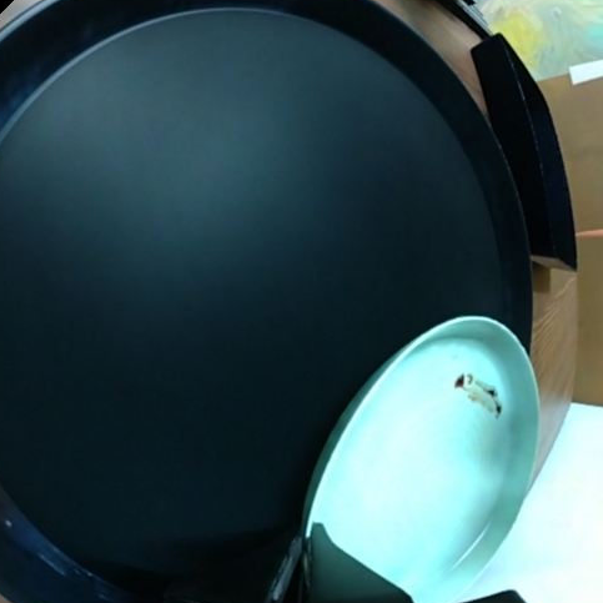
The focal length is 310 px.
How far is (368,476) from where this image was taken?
0.383ft

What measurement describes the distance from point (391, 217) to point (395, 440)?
0.104 m

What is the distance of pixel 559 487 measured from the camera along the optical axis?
33.8 centimetres

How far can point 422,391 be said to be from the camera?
134mm

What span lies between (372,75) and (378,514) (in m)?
0.227

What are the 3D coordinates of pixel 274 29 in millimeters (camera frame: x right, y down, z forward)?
(-16, -127, 104)

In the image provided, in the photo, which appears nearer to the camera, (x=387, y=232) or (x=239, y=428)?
(x=239, y=428)

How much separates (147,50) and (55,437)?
0.441ft

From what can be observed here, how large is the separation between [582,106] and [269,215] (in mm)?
792

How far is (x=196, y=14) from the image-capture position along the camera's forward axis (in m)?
0.085

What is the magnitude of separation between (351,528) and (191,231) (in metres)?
0.137

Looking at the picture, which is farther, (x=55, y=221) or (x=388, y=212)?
(x=388, y=212)

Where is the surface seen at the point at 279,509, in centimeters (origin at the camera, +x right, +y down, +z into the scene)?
(-1.1, 8.5, 10.6)

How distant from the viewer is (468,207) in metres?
0.183

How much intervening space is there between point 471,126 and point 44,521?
0.309 meters

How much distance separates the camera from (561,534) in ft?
0.816

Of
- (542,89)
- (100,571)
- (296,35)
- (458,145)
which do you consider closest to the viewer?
(100,571)

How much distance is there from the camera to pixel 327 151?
0.392 feet

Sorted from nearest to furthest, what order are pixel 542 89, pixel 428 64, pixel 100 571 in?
pixel 100 571 < pixel 428 64 < pixel 542 89

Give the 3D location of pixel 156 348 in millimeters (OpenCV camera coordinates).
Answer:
(-44, 14, 86)

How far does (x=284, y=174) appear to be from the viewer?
109mm

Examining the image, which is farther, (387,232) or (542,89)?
(542,89)

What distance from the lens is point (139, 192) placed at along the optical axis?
82 millimetres
